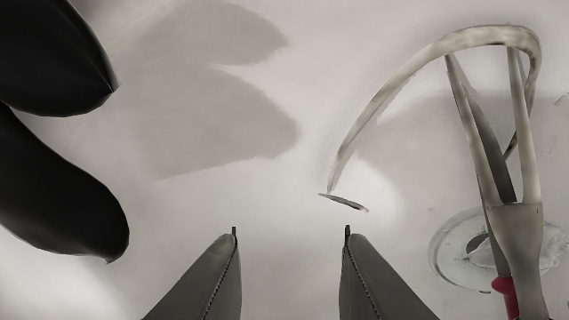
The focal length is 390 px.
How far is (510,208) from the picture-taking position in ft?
0.483

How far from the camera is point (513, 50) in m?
0.111

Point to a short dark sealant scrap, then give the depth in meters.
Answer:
(344,201), 0.176 meters

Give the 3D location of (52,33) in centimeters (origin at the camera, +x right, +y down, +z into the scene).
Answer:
(-3.6, -2.0, 6.2)

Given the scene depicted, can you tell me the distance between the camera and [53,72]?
0.066 meters

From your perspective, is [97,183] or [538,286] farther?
[538,286]

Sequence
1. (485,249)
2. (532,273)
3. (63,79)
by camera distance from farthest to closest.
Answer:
(485,249), (532,273), (63,79)

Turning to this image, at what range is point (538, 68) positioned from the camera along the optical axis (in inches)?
4.60

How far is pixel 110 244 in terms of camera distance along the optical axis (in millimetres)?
84

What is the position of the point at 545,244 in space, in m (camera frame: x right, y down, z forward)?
(0.125, 0.041, 0.189)

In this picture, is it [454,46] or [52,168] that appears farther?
[454,46]

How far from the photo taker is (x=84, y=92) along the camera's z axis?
67 mm

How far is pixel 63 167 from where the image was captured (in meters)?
0.074

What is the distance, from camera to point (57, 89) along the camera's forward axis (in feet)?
0.218

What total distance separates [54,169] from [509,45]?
4.47 inches

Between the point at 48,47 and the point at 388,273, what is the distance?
2.65 inches

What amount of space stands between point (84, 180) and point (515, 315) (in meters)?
0.198

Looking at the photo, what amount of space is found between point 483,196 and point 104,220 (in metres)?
0.131

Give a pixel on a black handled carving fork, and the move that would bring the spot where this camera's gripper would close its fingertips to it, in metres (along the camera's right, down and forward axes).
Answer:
(526, 218), offset (0.089, 0.000, 0.056)
